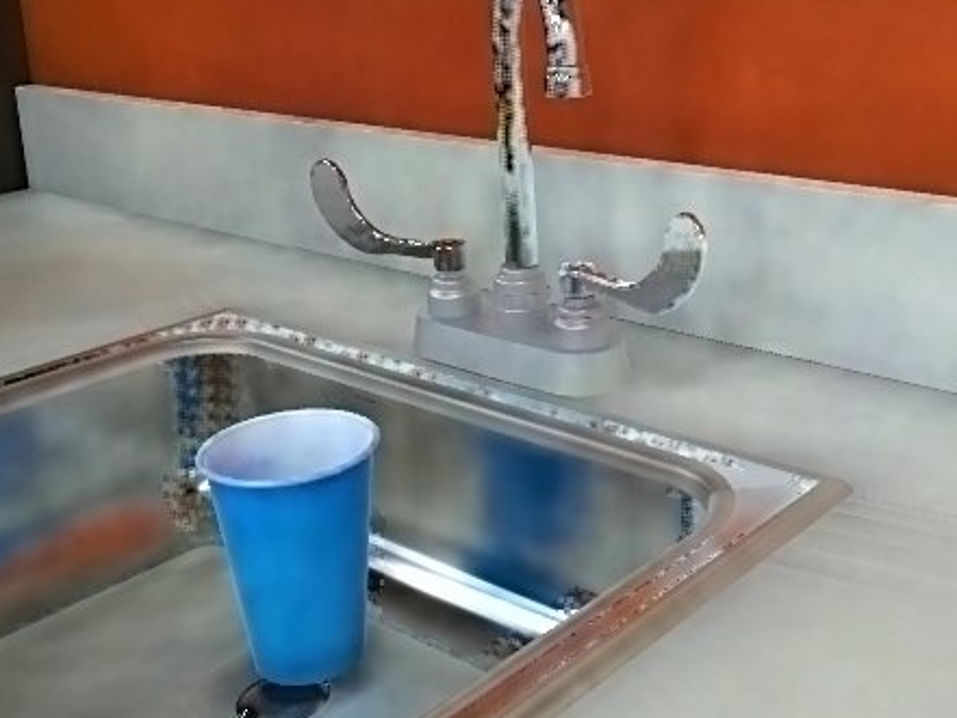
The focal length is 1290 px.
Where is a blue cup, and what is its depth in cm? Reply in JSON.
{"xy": [300, 623], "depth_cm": 63.3}
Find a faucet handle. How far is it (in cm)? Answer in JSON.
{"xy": [686, 233], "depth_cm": 63.6}
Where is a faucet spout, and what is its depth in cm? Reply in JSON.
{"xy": [504, 5], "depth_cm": 70.5}
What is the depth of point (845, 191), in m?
0.706
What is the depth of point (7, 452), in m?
0.734
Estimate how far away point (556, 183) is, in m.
0.839
